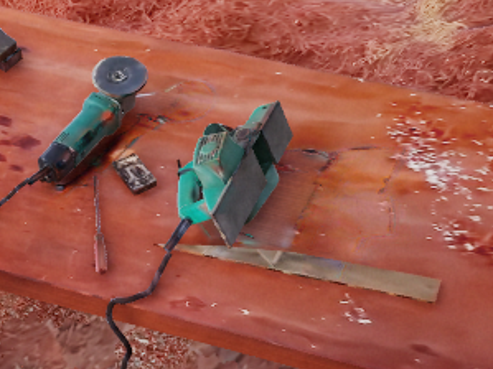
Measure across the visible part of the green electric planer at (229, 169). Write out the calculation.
Physical span ≈ 33.0 cm
Endpoints: (167, 251), (280, 104)
Span in pixels = √((280 - 167)² + (251 - 104)²) = 185 px
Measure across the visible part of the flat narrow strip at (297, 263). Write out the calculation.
Physical span ≈ 39.1 cm
Endpoints: (205, 245), (438, 292)
Span in pixels = √((438 - 205)² + (292 - 245)²) = 238 px
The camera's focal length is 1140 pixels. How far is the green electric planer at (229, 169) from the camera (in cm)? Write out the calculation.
Depth = focal length · physical span / span in pixels = 1140 · 33.0 / 185 = 203.4 cm
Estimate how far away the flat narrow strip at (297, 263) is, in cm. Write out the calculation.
Depth = focal length · physical span / span in pixels = 1140 · 39.1 / 238 = 187.3 cm
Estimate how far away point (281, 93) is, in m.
2.144
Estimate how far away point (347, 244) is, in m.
1.925
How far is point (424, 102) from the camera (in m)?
2.110
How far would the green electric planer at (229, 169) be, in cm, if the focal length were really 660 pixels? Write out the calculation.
Depth = focal length · physical span / span in pixels = 660 · 33.0 / 185 = 117.7 cm
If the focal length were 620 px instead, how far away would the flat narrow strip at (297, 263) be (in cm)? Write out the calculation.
Depth = focal length · physical span / span in pixels = 620 · 39.1 / 238 = 101.9 cm
